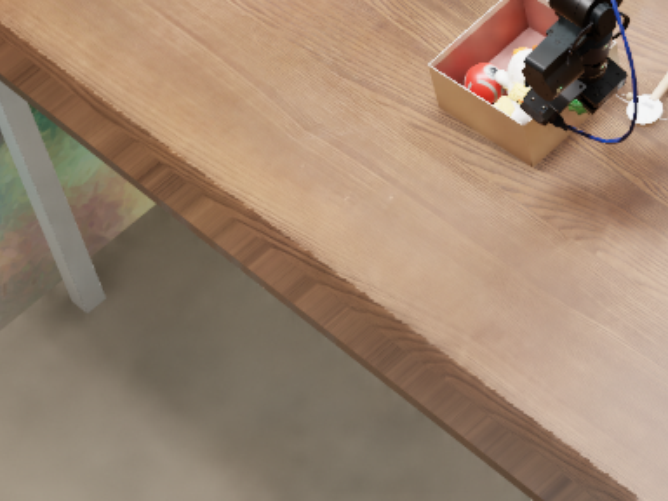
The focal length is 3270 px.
Query: Find the distance between the white rattle drum at x=651, y=110 and the camera. (in m) Roughly is fine.
Result: 4.6 m.
Query: hey which is further back, pixel x=559, y=388 or pixel x=360, y=484
Result: Pixel x=360, y=484 sits farther back.
Query: Guess how far pixel x=117, y=0 is from the lens. (in m) Roughly is fine.
Result: 4.9 m from the camera.
Query: Along the viewing direction, how far away is pixel x=493, y=477? (in m) Roughly is fine.
Result: The depth is 5.2 m.
Query: How far off is pixel x=308, y=244 from whoever took this picture? (in m) Roughly is fine.
Result: Its depth is about 4.6 m.
Query: From where this photo was taken, how far away is pixel x=394, y=174? (in m) Roughly is fine.
Result: Around 4.6 m.
